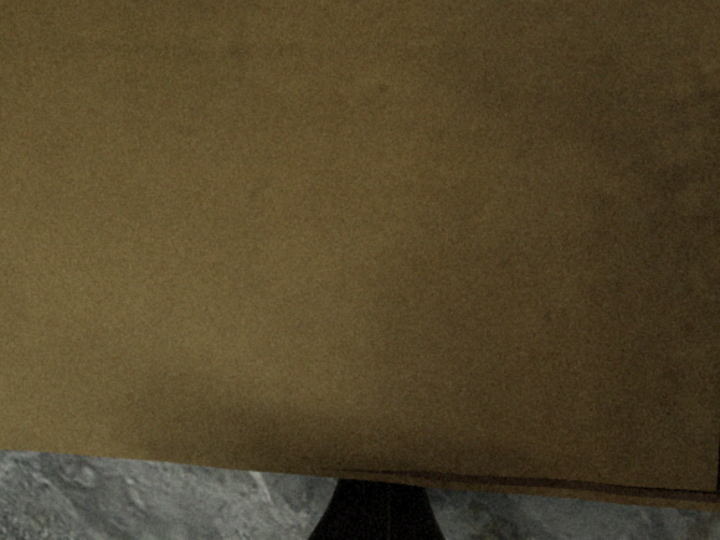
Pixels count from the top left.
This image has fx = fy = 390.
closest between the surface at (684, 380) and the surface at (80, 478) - The surface at (684, 380).
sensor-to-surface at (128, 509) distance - 4.7 inches.
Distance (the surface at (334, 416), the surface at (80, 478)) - 4.2 inches.
